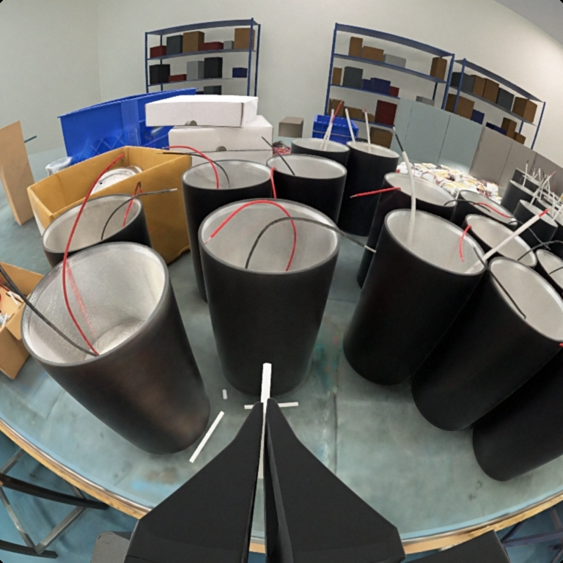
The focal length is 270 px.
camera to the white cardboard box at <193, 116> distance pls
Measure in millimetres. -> About 442 mm from the camera.
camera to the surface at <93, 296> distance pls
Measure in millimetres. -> About 168 mm from the camera.
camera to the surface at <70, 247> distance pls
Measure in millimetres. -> About 207 mm from the camera.
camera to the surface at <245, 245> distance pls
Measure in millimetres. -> About 235 mm from the camera.
